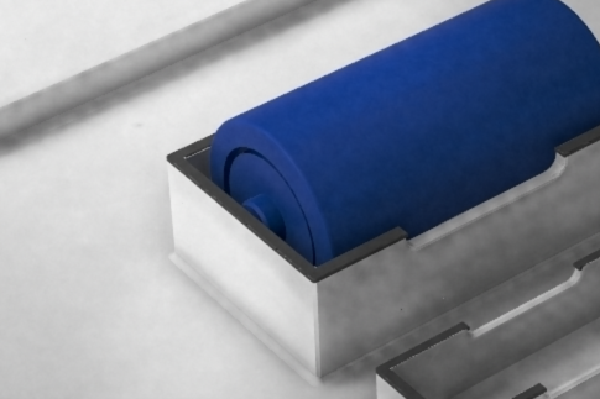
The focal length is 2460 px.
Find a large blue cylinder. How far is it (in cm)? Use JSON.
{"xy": [339, 173], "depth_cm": 36.4}
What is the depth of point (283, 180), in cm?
36.8
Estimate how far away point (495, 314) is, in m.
0.380
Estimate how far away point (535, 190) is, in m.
0.379
